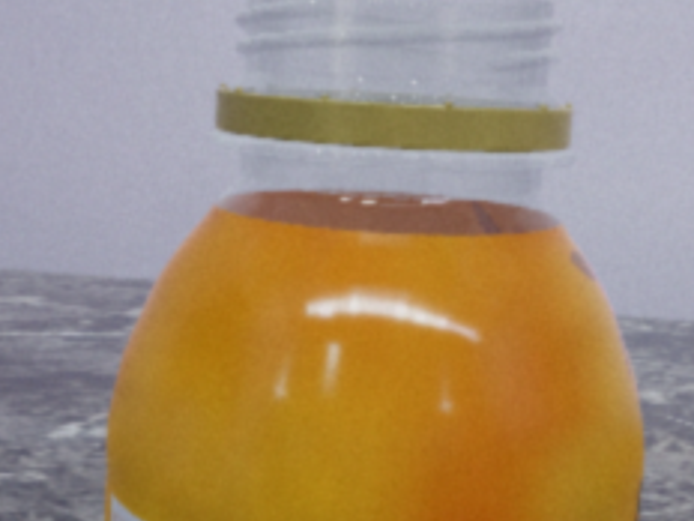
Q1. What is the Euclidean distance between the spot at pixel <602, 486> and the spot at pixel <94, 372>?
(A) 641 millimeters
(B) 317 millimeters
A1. B

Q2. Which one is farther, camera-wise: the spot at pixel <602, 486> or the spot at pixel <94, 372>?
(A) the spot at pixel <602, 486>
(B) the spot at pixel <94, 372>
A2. B

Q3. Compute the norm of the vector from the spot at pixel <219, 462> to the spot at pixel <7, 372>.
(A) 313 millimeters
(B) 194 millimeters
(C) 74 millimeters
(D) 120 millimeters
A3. A

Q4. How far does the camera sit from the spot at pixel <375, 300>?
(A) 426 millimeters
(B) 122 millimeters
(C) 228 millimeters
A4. B

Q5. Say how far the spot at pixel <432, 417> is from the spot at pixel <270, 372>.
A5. 16 millimeters

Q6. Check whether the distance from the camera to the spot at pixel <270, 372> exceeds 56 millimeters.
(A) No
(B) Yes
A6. B

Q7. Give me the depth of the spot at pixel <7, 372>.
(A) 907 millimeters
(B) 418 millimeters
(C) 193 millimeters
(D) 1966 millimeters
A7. B

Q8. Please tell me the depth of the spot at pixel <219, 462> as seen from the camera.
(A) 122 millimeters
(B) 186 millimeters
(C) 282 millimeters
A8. A

